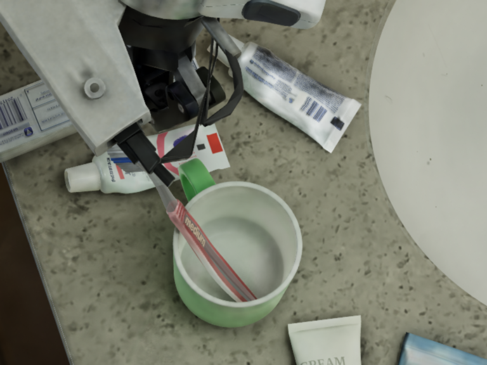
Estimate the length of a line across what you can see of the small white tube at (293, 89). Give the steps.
True size ≈ 3.2 cm
Edges: (278, 114), (304, 72)
Apparent size = √((304 - 278)² + (114 - 72)²) = 49 px
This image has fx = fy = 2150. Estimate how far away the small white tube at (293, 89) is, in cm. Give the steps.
Distance = focal length · true size / apparent size = 2150 · 3.2 / 49 = 140.4 cm
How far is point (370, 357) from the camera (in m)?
1.344
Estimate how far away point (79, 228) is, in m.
1.346
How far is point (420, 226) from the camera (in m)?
1.462
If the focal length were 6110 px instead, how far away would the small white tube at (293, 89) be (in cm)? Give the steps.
Distance = focal length · true size / apparent size = 6110 · 3.2 / 49 = 399.0 cm
